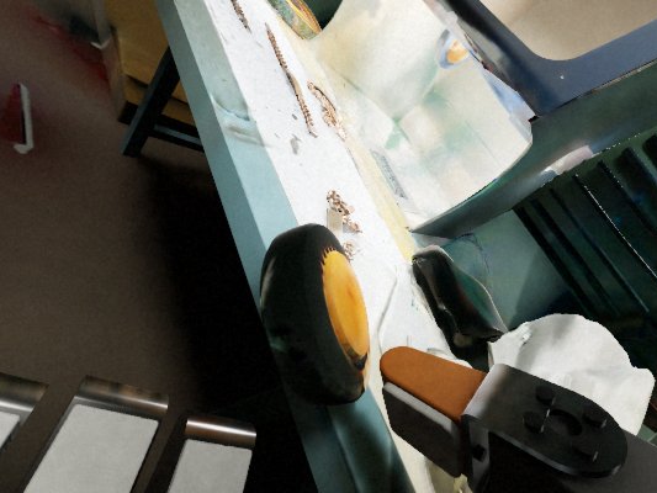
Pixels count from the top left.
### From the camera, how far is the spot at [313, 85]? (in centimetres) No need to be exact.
34

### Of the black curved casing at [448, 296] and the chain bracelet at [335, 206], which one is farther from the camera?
black curved casing

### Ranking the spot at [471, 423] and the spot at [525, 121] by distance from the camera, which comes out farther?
spot at [525, 121]

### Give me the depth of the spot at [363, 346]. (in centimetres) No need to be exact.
11

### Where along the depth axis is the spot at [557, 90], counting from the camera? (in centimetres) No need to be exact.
20

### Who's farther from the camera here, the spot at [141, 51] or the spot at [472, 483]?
spot at [141, 51]

